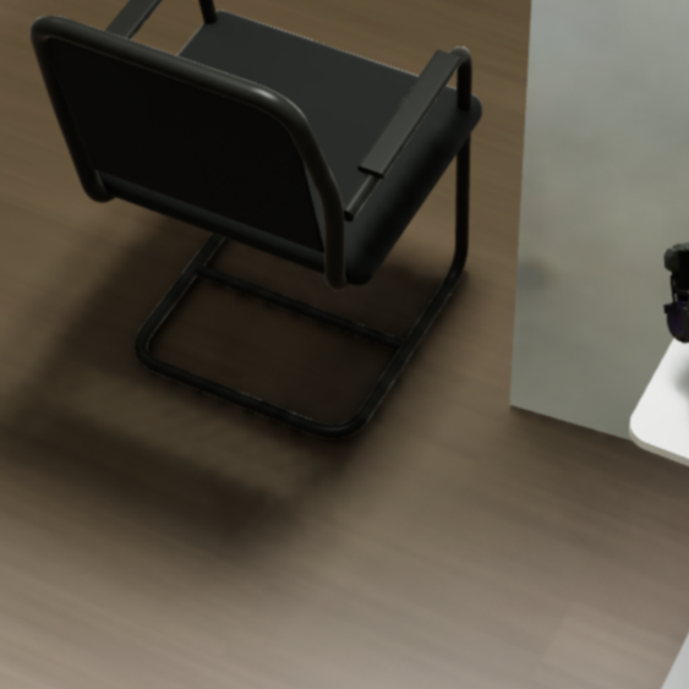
Of the spot at pixel (580, 520) and the spot at pixel (681, 293), the shallower in depth is the spot at pixel (681, 293).
Ranking the chair near (275, 184) and the spot at pixel (558, 427) by depth, the farther comes out as the spot at pixel (558, 427).
Going straight from the spot at pixel (558, 427) to the chair near (275, 184) covers 2.7 ft.
The photo places the spot at pixel (269, 584) at a depth of 11.8 ft.
The camera sees the spot at pixel (566, 610) at a depth of 11.6 ft.
The estimated depth of the spot at pixel (446, 595) from the camera is 11.7 ft.
The distance of the spot at pixel (446, 595) from the spot at pixel (681, 293) is about 3.1 ft.
The actual distance between the spot at pixel (566, 610) and the spot at pixel (580, 520) is close to 0.6 ft.
